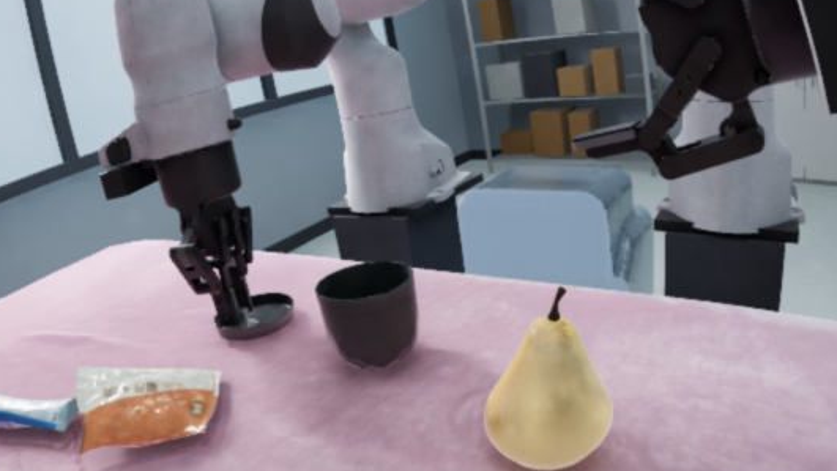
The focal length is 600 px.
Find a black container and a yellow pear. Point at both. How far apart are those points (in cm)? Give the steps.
Black container: pixel (361, 318), depth ≈ 42.5 cm
Yellow pear: pixel (572, 407), depth ≈ 29.1 cm
Offset in the image plane ≈ 11.6 cm
Depth offset = 42.5 − 29.1 = 13.4 cm
Total distance = √(offset in the image plane² + depth offset²) = √(11.6² + 13.4²) = 17.7 cm
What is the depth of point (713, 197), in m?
0.561
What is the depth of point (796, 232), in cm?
51.4
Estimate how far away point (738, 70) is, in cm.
23.0
